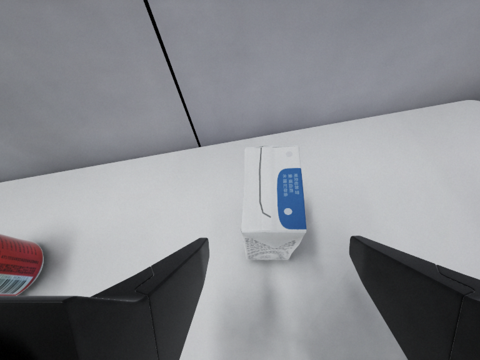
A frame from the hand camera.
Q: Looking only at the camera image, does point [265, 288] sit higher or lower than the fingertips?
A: lower
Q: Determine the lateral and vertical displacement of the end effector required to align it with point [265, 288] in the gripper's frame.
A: 0.0 centimetres left, 9.0 centimetres down
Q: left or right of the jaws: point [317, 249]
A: right
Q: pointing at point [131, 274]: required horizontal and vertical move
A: 13.5 centimetres left, 8.6 centimetres down
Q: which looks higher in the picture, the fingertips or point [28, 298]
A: the fingertips
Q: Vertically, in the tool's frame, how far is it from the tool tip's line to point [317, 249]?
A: 6.1 centimetres down
